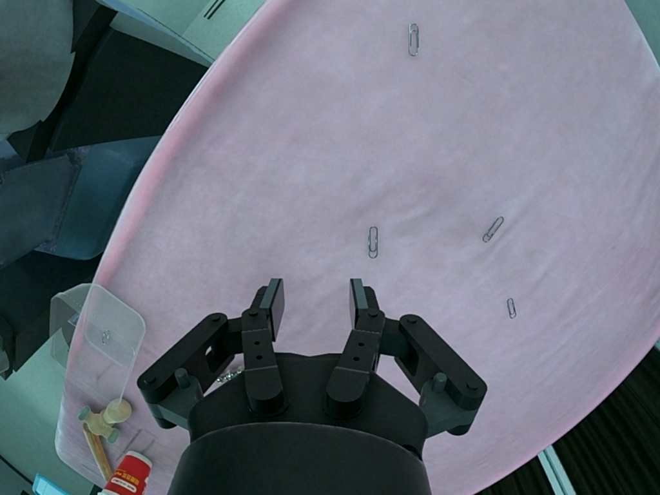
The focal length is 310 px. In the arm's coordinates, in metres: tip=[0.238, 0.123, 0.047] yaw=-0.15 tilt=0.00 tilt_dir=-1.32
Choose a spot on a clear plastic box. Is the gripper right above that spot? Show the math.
Clear plastic box: pixel (99, 371)
Spot straight below the gripper: (319, 248)
Gap right in the picture: about -0.280 m
Gap up in the picture: about -0.157 m
Picture right, in the arm's axes = (cos(yaw), sin(yaw)) = (cos(-0.15), sin(-0.15)) = (0.989, -0.149)
Picture up, in the arm's axes = (-sin(yaw), cos(yaw)) = (0.149, 0.989)
Move = gap right * picture right + gap up * picture up = -0.280 * (0.989, -0.149) + (-0.157) * (0.149, 0.989) = (-0.300, -0.114) m
Target = tip + move = (0.238, 0.123) + (-0.300, -0.114) = (-0.062, 0.009) m
Length of the move = sqrt((-0.300)^2 + (-0.114)^2) = 0.321 m
Lined up (within 0.02 m)? 0.321 >= 0.02, so no
